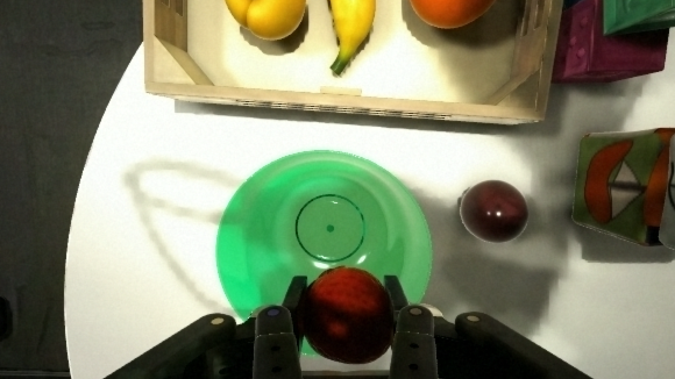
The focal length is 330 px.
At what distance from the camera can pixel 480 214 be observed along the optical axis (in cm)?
26.3

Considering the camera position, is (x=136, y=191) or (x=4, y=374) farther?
(x=4, y=374)

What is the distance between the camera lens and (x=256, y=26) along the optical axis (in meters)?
0.248

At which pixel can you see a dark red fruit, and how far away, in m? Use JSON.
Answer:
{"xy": [352, 336], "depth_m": 0.135}

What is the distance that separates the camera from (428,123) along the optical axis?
0.298m

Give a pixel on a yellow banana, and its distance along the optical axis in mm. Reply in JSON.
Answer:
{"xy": [349, 12], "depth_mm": 251}

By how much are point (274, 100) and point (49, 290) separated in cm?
138.6

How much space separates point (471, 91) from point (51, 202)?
136.0cm

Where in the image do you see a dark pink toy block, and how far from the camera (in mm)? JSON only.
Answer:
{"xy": [625, 56], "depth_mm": 234}

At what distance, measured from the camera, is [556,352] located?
32.2cm

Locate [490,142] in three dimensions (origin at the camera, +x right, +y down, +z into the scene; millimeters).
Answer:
(139, -43, 297)

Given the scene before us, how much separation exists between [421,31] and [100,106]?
1.141 m

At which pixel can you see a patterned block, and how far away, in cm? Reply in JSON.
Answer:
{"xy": [605, 157], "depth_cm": 25.8}

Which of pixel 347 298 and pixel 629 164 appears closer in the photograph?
pixel 347 298

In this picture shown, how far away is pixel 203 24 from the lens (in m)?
0.292

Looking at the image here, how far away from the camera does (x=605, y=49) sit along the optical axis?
0.234m

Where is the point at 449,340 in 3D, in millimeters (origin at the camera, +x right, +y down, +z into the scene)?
(38, 51, 111)

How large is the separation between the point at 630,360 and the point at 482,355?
1.111 feet

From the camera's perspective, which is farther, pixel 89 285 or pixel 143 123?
pixel 89 285

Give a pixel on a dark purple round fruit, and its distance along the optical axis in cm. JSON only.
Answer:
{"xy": [488, 215], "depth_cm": 25.9}

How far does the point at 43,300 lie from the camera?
3.867 feet

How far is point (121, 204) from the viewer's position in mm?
324
